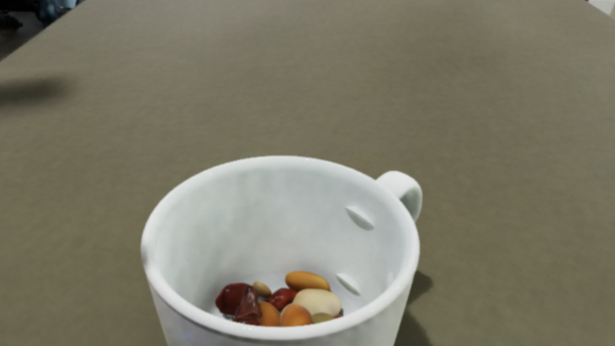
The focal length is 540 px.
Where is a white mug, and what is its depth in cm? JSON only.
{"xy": [311, 199], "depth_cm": 21.9}
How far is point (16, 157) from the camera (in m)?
0.360
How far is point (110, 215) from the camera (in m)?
0.304
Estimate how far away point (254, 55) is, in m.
0.520
